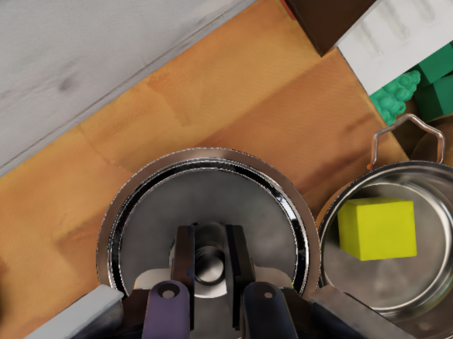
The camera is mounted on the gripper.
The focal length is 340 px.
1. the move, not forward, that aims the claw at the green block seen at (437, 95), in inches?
7.4 to the right; 1.6 up
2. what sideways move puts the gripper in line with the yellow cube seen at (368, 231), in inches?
3.2 to the right
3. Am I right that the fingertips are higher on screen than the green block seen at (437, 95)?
no
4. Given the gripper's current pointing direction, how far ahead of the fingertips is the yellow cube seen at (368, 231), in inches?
1.1
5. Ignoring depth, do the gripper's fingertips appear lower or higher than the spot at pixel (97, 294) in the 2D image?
higher
